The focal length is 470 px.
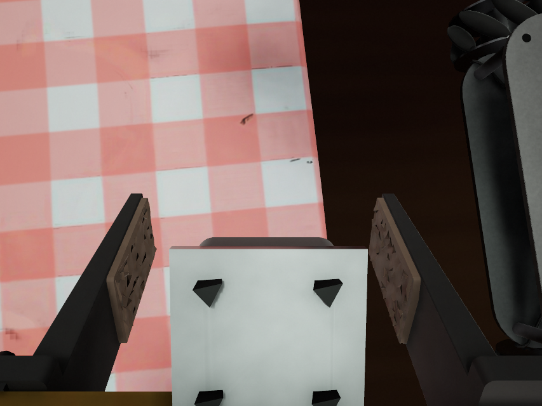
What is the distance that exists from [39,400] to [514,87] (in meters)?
0.70

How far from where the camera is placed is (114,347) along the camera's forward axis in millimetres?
130

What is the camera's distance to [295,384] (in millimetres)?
66

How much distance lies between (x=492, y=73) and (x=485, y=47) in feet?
0.18

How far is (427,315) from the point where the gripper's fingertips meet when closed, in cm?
6.8

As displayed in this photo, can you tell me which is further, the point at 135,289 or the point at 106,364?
the point at 135,289

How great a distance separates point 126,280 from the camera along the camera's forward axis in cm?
13.5

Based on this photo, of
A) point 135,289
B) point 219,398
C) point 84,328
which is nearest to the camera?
point 219,398

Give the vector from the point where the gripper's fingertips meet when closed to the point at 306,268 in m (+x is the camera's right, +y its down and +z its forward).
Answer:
(0.008, 0.001, -0.105)

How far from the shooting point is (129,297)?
0.14 meters

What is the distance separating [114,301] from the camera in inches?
4.99

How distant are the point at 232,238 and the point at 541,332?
2.443 feet

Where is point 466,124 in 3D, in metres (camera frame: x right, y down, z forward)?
(0.323, -0.130, 0.781)

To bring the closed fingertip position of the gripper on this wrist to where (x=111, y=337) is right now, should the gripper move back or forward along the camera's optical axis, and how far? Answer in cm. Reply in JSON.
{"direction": "back", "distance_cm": 4.1}

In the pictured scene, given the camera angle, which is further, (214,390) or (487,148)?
(487,148)

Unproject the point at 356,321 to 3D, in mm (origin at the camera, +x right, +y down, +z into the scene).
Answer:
(12, 16, 65)

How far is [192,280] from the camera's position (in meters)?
0.06

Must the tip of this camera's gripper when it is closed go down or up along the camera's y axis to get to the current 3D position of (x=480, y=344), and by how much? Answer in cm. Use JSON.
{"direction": "down", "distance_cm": 2.3}

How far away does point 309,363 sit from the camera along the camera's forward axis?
6.5cm

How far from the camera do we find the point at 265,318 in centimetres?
6.4

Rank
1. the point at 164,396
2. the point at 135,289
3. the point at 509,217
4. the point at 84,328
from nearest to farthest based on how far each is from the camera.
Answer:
the point at 164,396 → the point at 84,328 → the point at 135,289 → the point at 509,217

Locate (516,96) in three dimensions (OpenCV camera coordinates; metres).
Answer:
(0.334, -0.145, 0.645)

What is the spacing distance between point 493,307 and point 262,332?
0.79 meters

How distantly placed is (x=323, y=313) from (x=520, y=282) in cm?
80.6

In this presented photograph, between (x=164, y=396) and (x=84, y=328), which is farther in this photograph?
(x=84, y=328)

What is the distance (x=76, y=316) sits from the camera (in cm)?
11.0
